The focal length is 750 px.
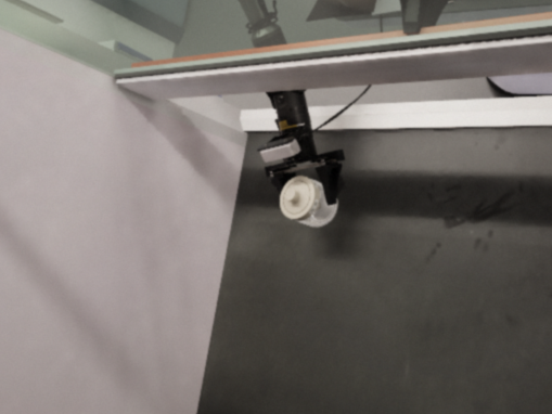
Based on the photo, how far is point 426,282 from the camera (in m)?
1.28

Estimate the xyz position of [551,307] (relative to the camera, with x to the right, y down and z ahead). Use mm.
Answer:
(411, 150, 1135)

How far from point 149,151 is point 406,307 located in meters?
0.56

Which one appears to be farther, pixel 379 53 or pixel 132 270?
pixel 132 270

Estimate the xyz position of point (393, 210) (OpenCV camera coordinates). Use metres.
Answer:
(0.208, 0.007, 1.350)

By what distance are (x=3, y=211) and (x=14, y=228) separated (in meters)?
0.03

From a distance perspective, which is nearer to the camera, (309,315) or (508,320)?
(508,320)

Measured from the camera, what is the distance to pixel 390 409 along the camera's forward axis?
1.27 meters

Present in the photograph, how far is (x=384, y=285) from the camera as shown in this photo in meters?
1.33

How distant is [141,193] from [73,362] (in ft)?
1.09

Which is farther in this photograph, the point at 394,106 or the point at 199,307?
the point at 199,307

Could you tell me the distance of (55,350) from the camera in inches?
50.62

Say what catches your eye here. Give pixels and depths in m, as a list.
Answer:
- jar (319, 212): 1.337 m

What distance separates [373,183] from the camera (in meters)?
1.39

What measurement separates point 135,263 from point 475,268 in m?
0.61

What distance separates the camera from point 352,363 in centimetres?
133.3

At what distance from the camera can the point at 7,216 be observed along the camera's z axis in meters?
1.21

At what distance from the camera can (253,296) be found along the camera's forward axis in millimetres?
1516
